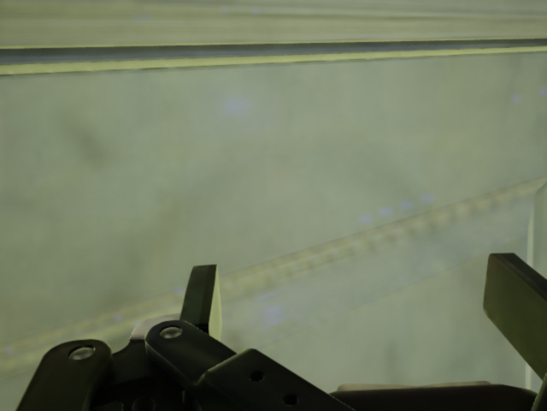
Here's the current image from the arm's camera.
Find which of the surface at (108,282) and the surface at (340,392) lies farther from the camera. surface at (108,282)
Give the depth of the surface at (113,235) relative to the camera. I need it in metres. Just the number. 0.218
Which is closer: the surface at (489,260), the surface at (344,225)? surface at (489,260)
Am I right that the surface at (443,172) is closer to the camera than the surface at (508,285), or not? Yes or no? no
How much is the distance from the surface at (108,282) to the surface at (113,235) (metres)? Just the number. 0.021
